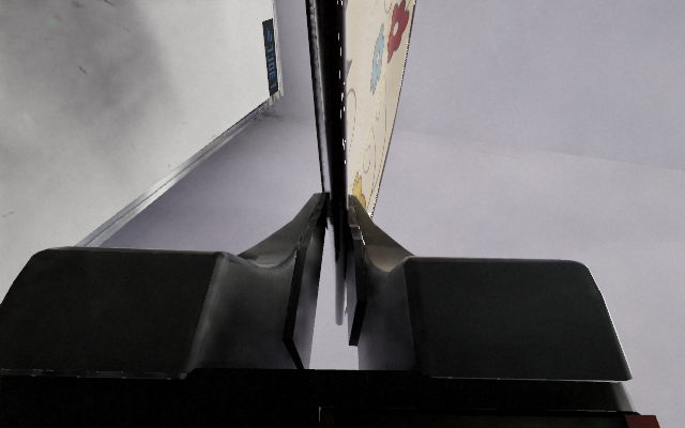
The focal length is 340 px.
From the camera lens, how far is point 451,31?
20.55 inches

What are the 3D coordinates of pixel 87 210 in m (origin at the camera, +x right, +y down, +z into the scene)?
(-0.224, -0.003, 0.300)

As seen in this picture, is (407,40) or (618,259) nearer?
(407,40)

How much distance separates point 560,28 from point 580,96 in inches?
4.32

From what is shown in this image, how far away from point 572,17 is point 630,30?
7.7 centimetres

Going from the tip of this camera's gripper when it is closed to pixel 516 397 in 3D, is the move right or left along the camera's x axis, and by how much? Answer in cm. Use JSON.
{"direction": "right", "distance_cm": 1.8}

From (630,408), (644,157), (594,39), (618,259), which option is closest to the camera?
(630,408)

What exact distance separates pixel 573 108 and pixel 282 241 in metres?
0.610

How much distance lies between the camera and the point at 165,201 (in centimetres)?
46.2

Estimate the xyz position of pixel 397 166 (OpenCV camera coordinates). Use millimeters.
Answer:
(88, -76, 544)

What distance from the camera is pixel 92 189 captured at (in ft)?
0.988

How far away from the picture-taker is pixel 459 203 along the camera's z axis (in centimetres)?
47.0

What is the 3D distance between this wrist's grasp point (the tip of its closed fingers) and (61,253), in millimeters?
114

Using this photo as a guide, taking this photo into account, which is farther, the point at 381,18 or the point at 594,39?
the point at 594,39

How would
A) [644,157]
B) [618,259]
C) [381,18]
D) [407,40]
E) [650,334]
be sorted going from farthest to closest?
1. [644,157]
2. [618,259]
3. [650,334]
4. [407,40]
5. [381,18]

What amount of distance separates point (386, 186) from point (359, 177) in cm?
29.5

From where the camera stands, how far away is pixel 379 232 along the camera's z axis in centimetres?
10.2

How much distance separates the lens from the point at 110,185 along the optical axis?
0.318 m

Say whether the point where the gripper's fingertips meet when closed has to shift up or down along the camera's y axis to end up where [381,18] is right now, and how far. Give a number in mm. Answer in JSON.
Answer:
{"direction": "up", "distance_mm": 91}

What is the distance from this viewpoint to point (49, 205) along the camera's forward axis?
0.269m

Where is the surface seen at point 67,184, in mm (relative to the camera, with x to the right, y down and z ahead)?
(-224, -24, 279)

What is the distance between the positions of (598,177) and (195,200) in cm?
60.0

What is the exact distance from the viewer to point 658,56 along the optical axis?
18.39 inches

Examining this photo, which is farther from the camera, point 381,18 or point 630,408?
point 381,18

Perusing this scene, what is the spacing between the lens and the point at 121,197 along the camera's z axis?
332 mm

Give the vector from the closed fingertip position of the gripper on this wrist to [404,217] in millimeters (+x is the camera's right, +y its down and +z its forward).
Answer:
(83, 15, 299)

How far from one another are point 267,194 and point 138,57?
8.55 inches
